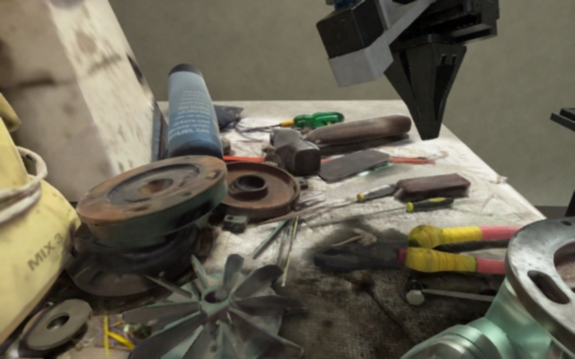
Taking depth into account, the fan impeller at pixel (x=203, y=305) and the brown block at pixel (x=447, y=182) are 28 centimeters apart.
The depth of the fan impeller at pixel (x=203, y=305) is 22 centimeters.
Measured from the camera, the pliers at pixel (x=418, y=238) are 29 centimeters away.
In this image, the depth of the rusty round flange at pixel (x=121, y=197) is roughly 30 centimeters.
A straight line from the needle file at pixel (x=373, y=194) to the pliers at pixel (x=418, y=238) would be 10 centimeters long.
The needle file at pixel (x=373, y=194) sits 38 centimeters from the camera.
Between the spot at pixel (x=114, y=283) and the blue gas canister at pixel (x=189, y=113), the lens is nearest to the spot at pixel (x=114, y=283).
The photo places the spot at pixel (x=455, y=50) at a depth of 29 centimeters.
